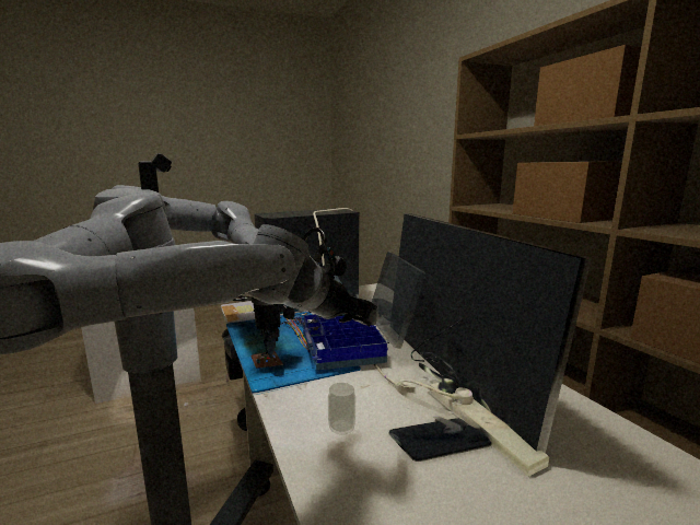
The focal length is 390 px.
<question>Please report the distance between the lens and the white power strip at (509,439). Reply in plain English.</question>
<answer>Along the camera's viewing axis, the white power strip at (509,439) is 0.764 m out.</answer>
<question>Tell me how far into the scene the flat black slab at (444,434) sits, measured from the camera. Reply in plain English.</question>
<answer>The flat black slab at (444,434) has a depth from the camera of 0.792 m.</answer>
<question>Estimate the camera's range to point (668,144). Reply in plain English.</question>
<answer>Point (668,144) has a depth from the camera of 1.310 m.</answer>
<question>Estimate the distance between the camera and point (430,266). Reply in plain English.</question>
<answer>From where the picture was taken, point (430,266) is about 1.090 m away.</answer>
<question>How far back from the lens is the grey translucent panel at (366,350)? Reply in plain English.</question>
<answer>Along the camera's viewing axis, the grey translucent panel at (366,350) is 1.035 m out.</answer>
<question>which is deeper the translucent container at (342,415) or the blue mat at (242,341)
Reply in plain English.</question>
<answer>Of the translucent container at (342,415) and the blue mat at (242,341), the more distant from the viewpoint is the blue mat.</answer>
<question>distance camera point (515,456)
Reply in plain English.</question>
<answer>The camera's distance to point (515,456) comes out to 0.723 m.</answer>
<question>please estimate depth for point (658,83)
Reply in plain English.</question>
<answer>The distance from the camera to point (658,83) is 1.225 m.</answer>
